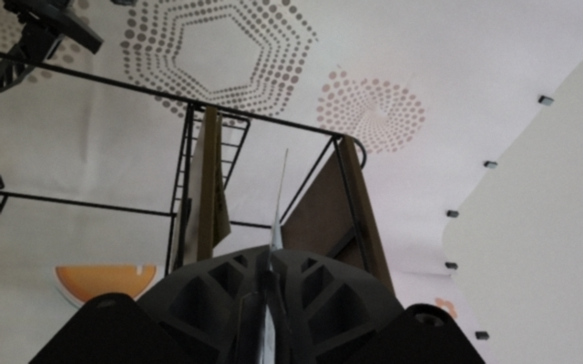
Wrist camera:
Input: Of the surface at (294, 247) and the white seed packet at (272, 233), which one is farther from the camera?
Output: I'd go with the surface at (294, 247).
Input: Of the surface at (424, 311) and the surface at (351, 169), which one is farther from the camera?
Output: I'd go with the surface at (351, 169).
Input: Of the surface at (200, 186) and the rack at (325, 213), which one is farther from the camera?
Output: I'd go with the rack at (325, 213).
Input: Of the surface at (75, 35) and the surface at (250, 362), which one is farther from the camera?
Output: I'd go with the surface at (75, 35).
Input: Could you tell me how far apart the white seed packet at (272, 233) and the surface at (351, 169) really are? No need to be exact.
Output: About 0.23 m.
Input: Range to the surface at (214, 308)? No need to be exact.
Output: About 0.08 m from the camera.
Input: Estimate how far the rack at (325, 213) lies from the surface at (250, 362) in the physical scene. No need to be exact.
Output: Roughly 0.31 m.
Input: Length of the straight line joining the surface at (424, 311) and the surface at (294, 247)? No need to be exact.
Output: ~0.38 m
